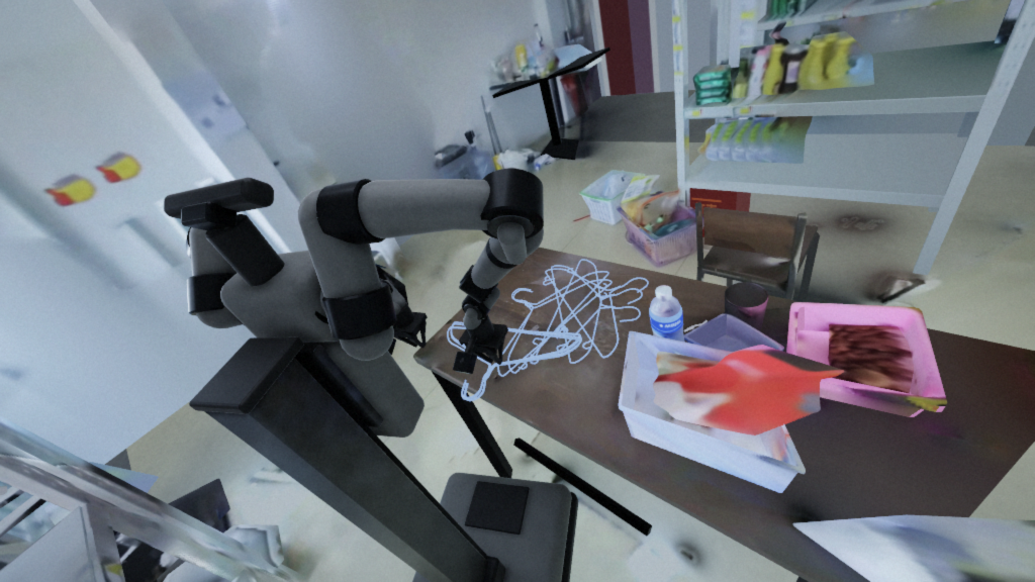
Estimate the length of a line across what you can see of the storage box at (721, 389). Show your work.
True span ≈ 22.2 cm
Endpoints: (695, 460), (736, 350)
Span in pixels = √((736 - 695)² + (460 - 350)²) = 117 px
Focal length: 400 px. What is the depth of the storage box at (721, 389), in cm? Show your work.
Distance from the camera = focal length · true span / span in pixels = 400 · 22.2 / 117 = 75.9 cm
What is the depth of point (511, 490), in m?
1.39
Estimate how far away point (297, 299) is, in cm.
58.8
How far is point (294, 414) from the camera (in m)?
0.60
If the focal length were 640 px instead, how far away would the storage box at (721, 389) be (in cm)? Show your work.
Distance from the camera = focal length · true span / span in pixels = 640 · 22.2 / 117 = 121.4 cm
